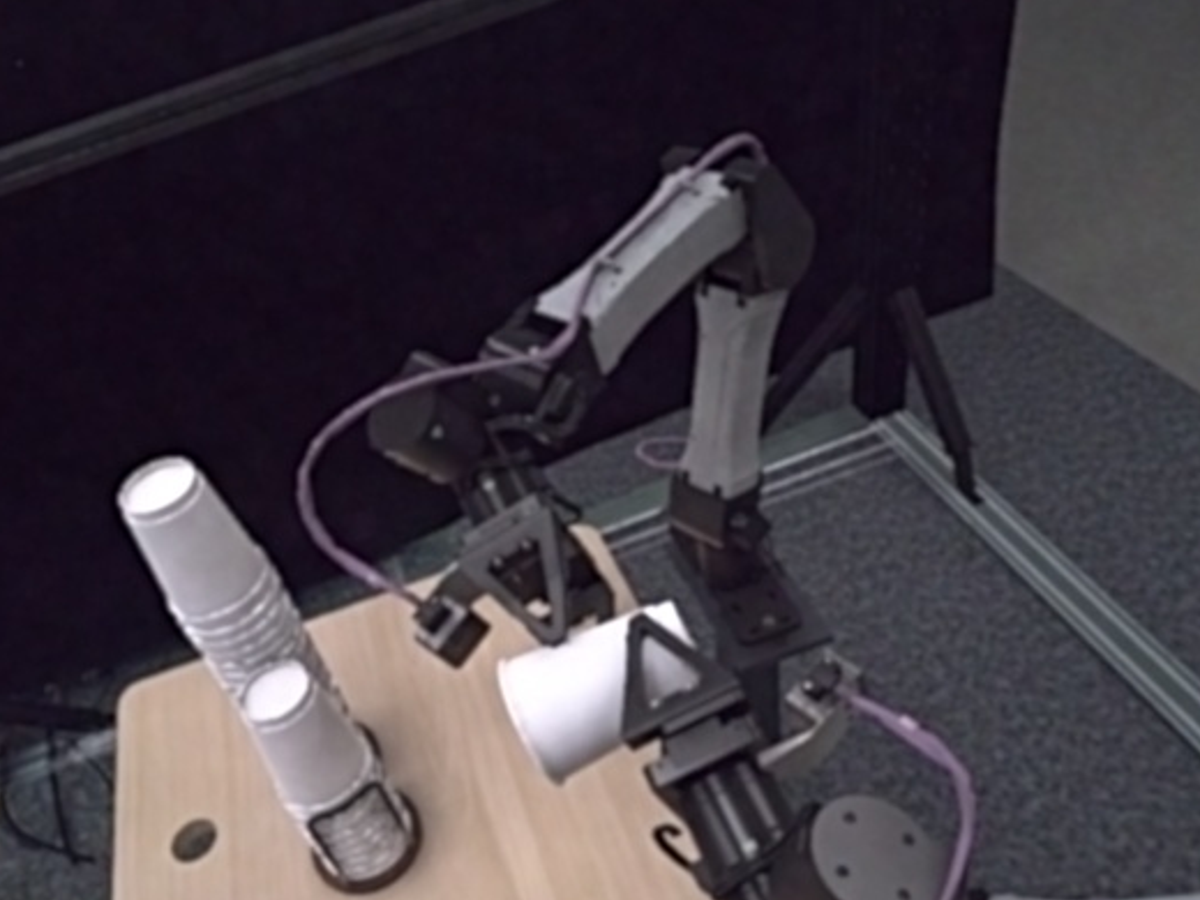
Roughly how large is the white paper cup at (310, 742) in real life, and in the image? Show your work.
Physical size ≈ 12.9 cm
Edges: (271, 664), (339, 800)
Size in the image = √((339 − 271)² + (800 − 664)²) = 152 px
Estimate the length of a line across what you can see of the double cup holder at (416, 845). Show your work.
Physical size ≈ 10.9 cm
Edges: (316, 872), (417, 811)
Size in the image = √((417 − 316)² + (872 − 811)²) = 118 px
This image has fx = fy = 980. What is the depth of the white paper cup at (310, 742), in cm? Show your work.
Distance = focal length × physical size ÷ size in the image = 980 × 12.9 ÷ 152 = 83.2 cm
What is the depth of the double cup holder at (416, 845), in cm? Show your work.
Distance = focal length × physical size ÷ size in the image = 980 × 10.9 ÷ 118 = 90.5 cm
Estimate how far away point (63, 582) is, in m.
2.204
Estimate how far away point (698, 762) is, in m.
0.503
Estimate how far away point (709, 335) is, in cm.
86.2
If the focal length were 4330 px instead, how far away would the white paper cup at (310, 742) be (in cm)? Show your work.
Distance = focal length × physical size ÷ size in the image = 4330 × 12.9 ÷ 152 = 367.5 cm
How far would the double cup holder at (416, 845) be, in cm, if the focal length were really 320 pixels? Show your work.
Distance = focal length × physical size ÷ size in the image = 320 × 10.9 ÷ 118 = 29.6 cm
